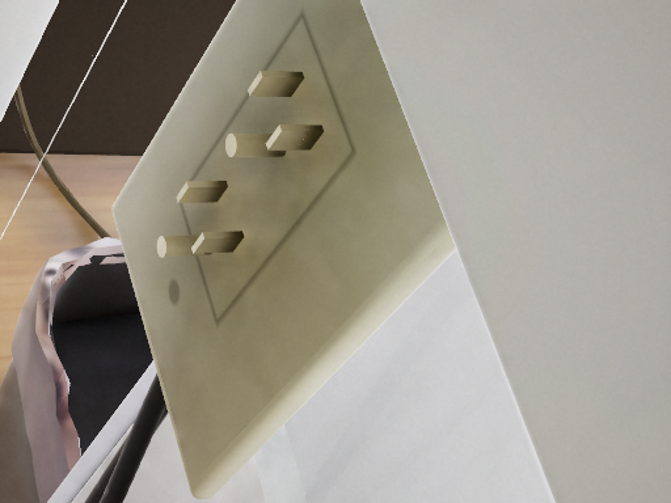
- Using depth, how far is the plug @ 252,142 from the black cord @ 144,426?
(1) 22.7 centimetres
(2) 62.6 centimetres
(3) 13.7 centimetres
(4) 37.7 centimetres
- 3
- camera to the plug @ 252,142 distance pls
(1) 14.6 centimetres
(2) 28.3 centimetres
(3) 54.6 centimetres
(4) 7.6 centimetres
- 2
- From the camera's point of view, which is nearer: point 379,130 or the black cord @ 144,426?
(1) the black cord @ 144,426
(2) point 379,130
- 2
